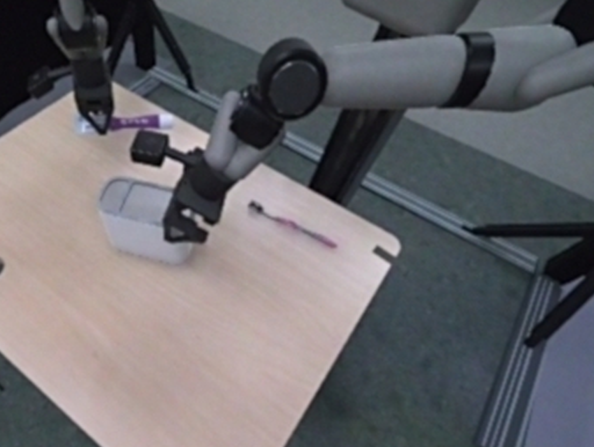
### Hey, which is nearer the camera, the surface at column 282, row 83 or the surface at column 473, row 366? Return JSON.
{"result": "surface at column 282, row 83"}

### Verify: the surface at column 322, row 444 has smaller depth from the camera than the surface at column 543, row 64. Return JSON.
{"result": false}

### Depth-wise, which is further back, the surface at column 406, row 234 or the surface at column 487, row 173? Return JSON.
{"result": "surface at column 487, row 173"}

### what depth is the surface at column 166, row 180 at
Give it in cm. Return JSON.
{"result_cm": 69}

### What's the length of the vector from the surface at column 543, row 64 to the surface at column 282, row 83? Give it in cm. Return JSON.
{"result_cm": 22}

